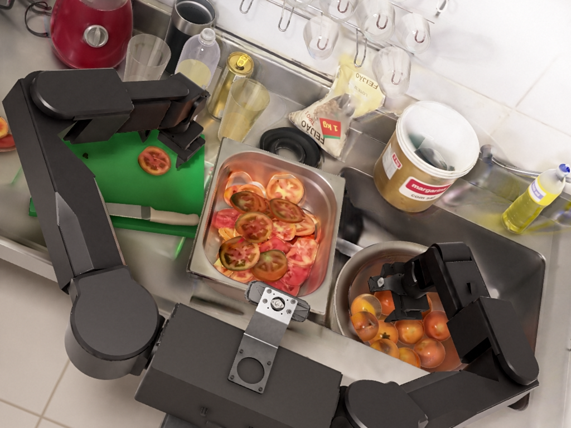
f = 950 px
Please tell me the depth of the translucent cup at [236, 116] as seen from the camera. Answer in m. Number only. 1.90
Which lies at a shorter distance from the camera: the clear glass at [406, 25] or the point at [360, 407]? point at [360, 407]
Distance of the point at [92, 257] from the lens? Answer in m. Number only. 1.34
